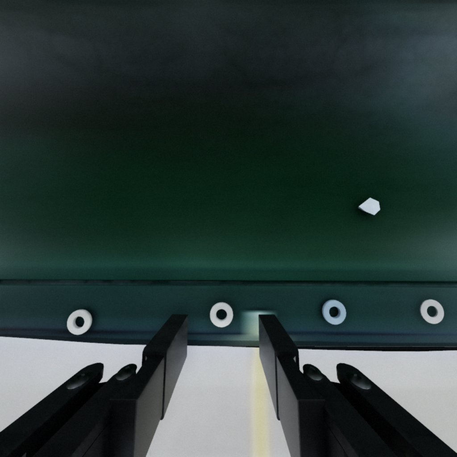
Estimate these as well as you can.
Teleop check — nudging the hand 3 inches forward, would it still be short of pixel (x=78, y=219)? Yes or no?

no

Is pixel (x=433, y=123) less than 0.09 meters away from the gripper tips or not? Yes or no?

no

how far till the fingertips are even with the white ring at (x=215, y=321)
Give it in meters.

0.025 meters forward.

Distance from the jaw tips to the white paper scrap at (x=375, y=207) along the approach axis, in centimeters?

About 3.0 centimeters.

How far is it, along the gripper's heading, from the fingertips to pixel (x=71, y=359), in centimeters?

2.5 centimeters along the approach axis.

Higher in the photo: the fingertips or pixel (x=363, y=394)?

The fingertips are higher in the photo.

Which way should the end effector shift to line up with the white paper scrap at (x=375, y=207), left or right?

Right, that's it.

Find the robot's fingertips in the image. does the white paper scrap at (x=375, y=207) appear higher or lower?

The white paper scrap at (x=375, y=207) is higher in the image.

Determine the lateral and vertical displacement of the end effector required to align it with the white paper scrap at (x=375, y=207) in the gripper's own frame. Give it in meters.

Shift 0.105 meters right and 0.066 meters up.

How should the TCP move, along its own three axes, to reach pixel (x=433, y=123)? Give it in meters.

It's 0.164 meters right, 0.135 meters up and 0.035 meters forward in the gripper's frame.

